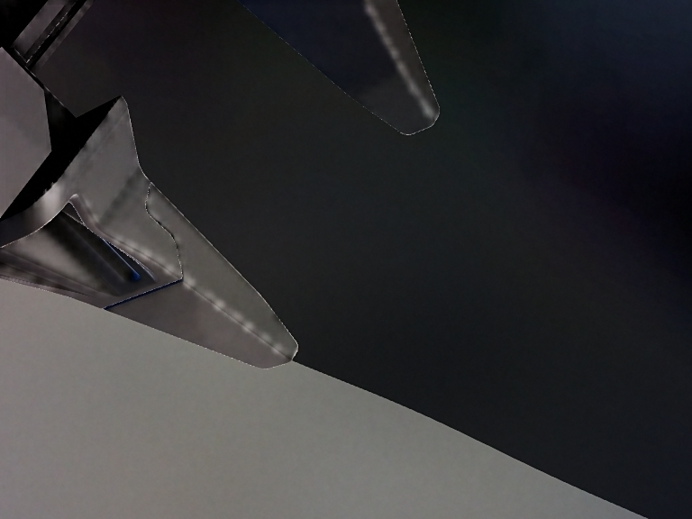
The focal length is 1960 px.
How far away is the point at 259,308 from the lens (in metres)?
0.39

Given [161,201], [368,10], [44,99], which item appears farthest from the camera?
[368,10]

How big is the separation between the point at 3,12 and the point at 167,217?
5.0 cm

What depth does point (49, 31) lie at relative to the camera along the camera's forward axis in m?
0.38

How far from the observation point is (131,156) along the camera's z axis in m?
0.36

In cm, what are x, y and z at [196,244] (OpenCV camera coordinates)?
(-2.9, -0.3, 37.9)

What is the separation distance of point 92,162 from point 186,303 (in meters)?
0.05

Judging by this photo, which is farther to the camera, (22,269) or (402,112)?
(402,112)

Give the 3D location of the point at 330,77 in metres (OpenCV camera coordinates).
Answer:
(-0.004, -0.041, 0.445)

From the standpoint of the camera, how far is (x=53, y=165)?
0.35 meters

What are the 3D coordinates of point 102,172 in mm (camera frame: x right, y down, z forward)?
(-44, -16, 353)

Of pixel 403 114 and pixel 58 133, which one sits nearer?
pixel 58 133

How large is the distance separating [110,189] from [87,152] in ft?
0.05

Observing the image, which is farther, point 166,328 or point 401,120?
point 401,120

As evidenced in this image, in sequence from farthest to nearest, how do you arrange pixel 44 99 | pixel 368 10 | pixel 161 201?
1. pixel 368 10
2. pixel 161 201
3. pixel 44 99

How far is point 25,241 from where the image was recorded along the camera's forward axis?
0.38 meters

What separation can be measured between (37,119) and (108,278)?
0.06m

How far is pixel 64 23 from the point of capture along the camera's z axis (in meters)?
0.38

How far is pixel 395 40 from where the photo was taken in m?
0.43

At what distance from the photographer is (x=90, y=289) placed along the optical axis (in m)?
0.39

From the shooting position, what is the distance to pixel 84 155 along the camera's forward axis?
34.5 cm

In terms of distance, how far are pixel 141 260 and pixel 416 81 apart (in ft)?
0.30

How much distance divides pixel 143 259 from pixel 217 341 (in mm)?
33
